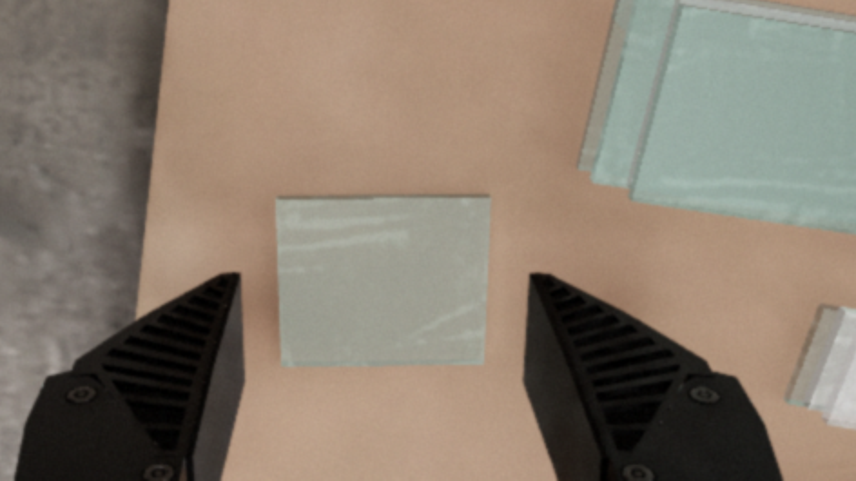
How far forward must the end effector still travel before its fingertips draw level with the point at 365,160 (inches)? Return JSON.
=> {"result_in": 0.6}
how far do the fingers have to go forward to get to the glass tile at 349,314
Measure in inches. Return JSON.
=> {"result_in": 0.5}
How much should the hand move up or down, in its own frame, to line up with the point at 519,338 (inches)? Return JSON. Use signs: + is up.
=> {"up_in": -0.6}
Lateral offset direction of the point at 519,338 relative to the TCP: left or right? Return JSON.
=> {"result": "right"}
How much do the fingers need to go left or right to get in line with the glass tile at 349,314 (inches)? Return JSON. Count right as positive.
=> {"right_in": -0.3}
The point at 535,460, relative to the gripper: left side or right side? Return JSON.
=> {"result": "right"}
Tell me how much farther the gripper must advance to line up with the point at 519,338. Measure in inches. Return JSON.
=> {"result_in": 0.6}
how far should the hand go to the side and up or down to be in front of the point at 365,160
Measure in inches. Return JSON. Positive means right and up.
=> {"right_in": -0.2, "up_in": 1.3}
